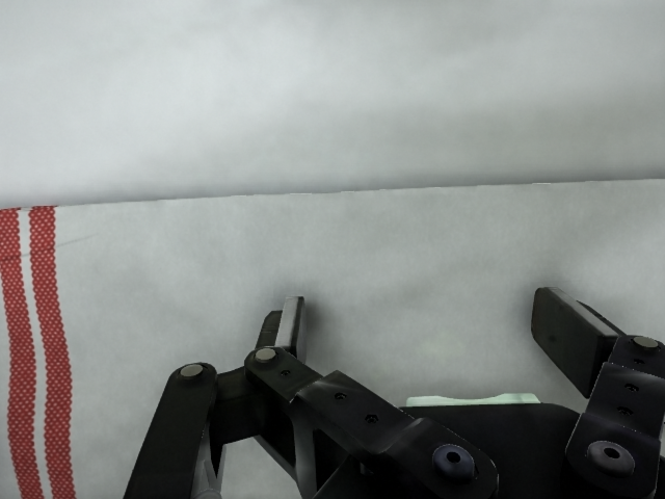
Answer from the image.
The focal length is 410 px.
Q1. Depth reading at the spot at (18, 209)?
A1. About 156 millimeters

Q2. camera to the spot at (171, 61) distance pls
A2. About 155 millimeters

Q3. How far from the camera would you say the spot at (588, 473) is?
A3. About 66 millimeters

